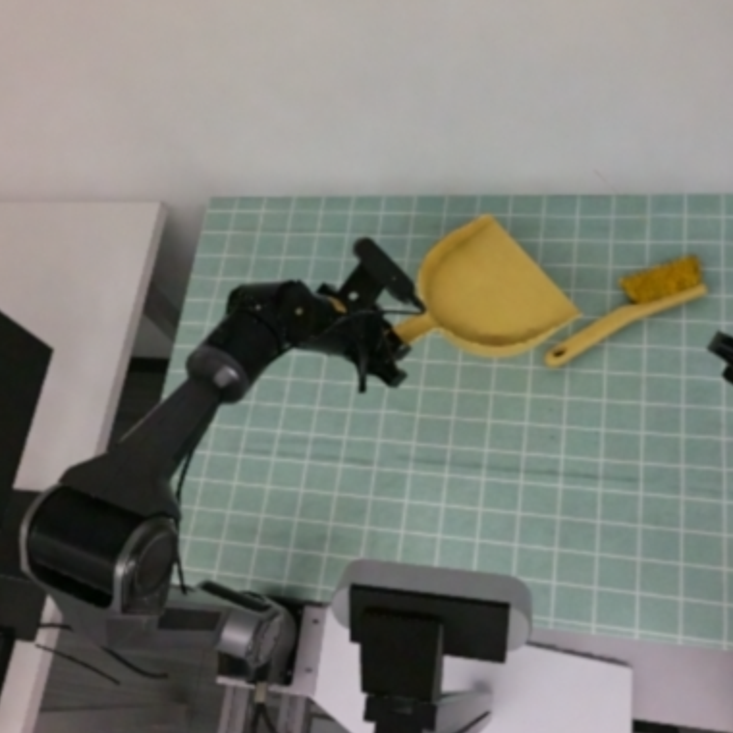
1. Depth estimate for the yellow brush @ <651, 288>, please. Tell me briefly.
Roughly 0.978 meters.
2. need distance the spot at pixel <450, 539> to the yellow brush @ <651, 288>
Tell me briefly.
Just about 0.419 meters.
3. how far away is the yellow dustpan @ <475, 294> from the camera in this shot
Tell me briefly.
0.934 meters from the camera.
4. What's the extra depth of the spot at pixel <213, 199> beyond the spot at pixel <398, 662>? Tell me briefly.
Close to 0.896 meters.
5. Do you think the spot at pixel <597, 670> or the spot at pixel <390, 434> is closer to the camera? Answer in a sentence.
The spot at pixel <597, 670> is closer to the camera.
6. camera distance: the spot at pixel <234, 178> less than the spot at pixel <280, 515>?
nope
